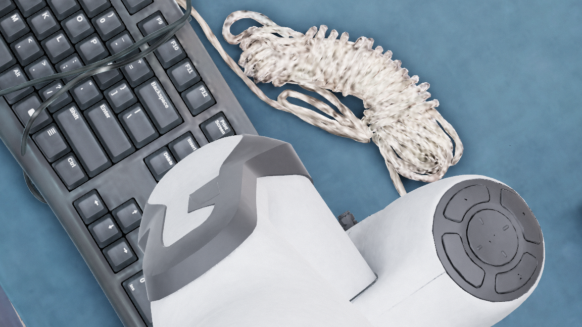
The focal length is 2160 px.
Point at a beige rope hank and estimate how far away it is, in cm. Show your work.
Location: (405, 118)
Opposite edges: (235, 11), (462, 154)
Size in pixels = sqrt((462 - 235)^2 + (154 - 11)^2) = 268 px
Physical size: about 18.7 cm
Depth = focal length * physical size / size in pixels = 2160 * 18.7 / 268 = 150.7 cm
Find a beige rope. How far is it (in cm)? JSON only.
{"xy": [311, 117], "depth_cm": 150.4}
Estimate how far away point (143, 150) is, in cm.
147.4
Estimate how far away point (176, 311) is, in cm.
97.2
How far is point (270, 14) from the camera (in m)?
1.524
